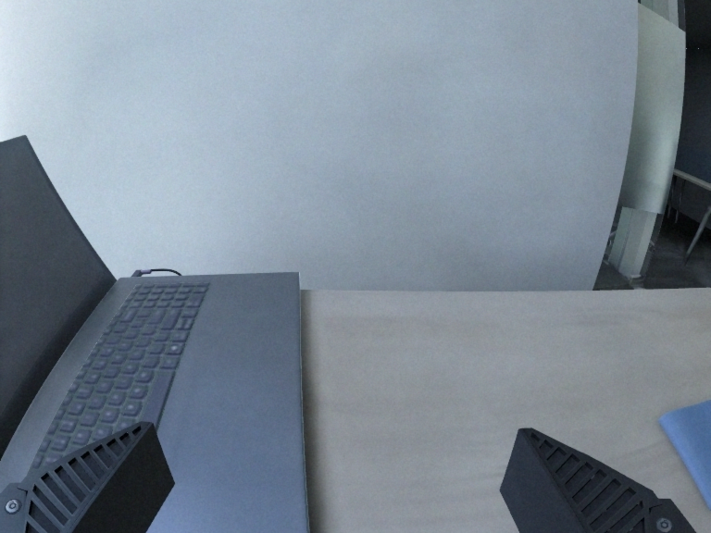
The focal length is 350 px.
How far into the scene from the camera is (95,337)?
292 mm

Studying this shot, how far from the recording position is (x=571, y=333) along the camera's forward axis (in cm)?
34.3

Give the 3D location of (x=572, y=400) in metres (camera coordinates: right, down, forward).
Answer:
(0.194, 0.120, 0.259)

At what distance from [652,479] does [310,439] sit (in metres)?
0.276

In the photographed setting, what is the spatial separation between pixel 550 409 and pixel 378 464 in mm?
155

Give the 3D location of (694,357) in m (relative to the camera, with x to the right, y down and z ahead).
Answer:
(0.417, 0.112, 0.280)

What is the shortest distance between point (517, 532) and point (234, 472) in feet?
0.610

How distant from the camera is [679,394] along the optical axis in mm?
238

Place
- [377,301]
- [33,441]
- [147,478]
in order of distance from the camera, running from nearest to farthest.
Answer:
[147,478] < [33,441] < [377,301]

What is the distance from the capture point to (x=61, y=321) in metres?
0.283

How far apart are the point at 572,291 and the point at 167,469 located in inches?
19.37

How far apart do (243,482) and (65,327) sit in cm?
27.1

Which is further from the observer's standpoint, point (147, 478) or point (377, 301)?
point (377, 301)

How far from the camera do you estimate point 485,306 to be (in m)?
0.395

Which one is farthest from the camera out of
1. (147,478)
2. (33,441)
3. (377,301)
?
(377,301)

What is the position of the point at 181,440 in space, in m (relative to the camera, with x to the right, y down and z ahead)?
(-0.122, 0.123, 0.207)

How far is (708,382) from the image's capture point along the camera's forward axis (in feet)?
0.791

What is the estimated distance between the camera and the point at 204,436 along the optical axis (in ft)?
0.701

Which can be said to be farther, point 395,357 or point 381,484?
point 395,357

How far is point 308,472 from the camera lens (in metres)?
0.211

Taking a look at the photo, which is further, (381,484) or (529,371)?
(529,371)

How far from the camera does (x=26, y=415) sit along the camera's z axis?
188mm

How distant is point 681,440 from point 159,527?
0.401 meters
